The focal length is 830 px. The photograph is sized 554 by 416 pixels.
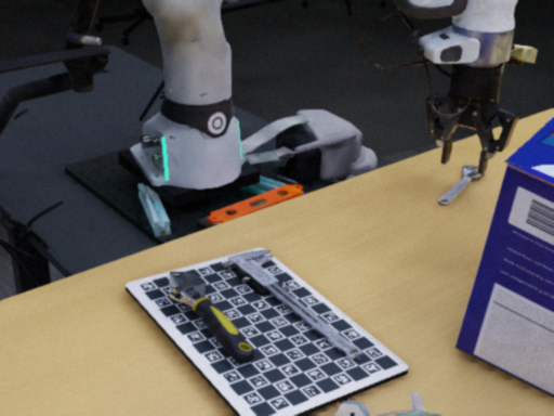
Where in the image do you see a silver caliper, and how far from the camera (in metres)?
(247, 274), 1.037 metres

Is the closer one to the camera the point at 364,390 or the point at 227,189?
the point at 364,390

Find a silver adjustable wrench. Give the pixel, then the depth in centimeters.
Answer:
[466, 169], 134.6 centimeters

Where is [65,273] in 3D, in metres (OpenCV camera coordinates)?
(-0.326, 0.101, 1.283)

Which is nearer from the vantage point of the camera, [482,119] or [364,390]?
[364,390]

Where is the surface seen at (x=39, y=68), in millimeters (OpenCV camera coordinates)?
(-604, -354, 2120)

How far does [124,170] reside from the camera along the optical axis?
156.2 cm

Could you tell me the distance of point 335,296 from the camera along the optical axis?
103.6 cm

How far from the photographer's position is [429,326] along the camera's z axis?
3.229 feet

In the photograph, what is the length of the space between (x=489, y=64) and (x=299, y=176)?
17.04 inches

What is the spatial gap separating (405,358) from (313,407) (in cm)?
14.6

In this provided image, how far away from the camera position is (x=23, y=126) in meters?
1.78

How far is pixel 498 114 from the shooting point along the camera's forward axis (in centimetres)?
122.9

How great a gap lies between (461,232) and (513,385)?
1.084 feet

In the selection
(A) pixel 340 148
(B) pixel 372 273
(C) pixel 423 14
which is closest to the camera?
(B) pixel 372 273

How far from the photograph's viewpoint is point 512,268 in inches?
33.65

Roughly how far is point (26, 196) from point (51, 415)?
28.56 inches

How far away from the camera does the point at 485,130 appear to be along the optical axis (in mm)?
1242

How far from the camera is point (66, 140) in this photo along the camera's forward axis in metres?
1.72
